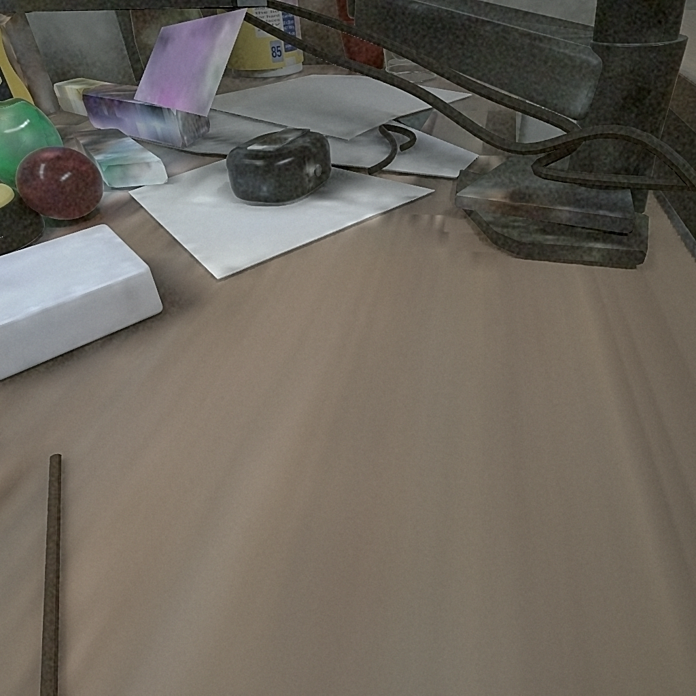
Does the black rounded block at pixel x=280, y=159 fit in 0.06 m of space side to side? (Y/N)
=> N.
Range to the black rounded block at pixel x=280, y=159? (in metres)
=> ~0.328 m.
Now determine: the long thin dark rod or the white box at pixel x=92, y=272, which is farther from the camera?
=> The white box.
